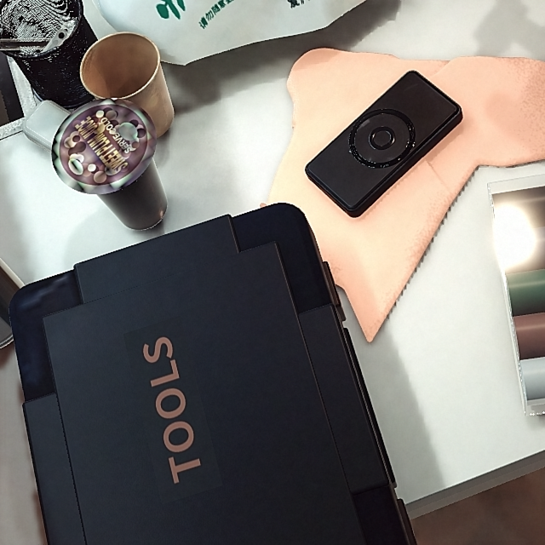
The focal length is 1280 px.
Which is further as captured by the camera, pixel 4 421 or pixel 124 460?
pixel 4 421

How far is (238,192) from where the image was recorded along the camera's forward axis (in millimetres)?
1200

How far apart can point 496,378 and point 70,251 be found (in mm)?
416

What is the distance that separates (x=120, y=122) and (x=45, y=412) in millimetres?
262

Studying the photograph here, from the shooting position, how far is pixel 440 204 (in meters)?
1.147

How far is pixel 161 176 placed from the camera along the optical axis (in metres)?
1.223

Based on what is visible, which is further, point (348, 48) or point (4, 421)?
point (348, 48)

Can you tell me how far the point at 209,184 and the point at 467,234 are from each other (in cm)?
24.9

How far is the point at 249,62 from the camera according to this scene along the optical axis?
1.257m

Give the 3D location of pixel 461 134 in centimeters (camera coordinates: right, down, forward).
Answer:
(17.3, -12.6, 117.3)

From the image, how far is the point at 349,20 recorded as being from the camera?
1255 mm

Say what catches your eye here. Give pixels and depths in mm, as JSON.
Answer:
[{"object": "dark cup", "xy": [116, 128], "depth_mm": 1117}, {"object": "black power bank", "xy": [370, 148], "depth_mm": 1165}]

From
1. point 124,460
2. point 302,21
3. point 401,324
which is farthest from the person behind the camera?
point 302,21

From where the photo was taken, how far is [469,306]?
1111 millimetres

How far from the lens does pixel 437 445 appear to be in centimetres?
106.6

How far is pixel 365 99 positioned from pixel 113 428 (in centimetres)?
40.4

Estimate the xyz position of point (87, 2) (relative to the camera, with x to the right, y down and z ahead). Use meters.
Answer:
(-0.192, -0.280, 1.325)

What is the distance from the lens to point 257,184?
3.936ft
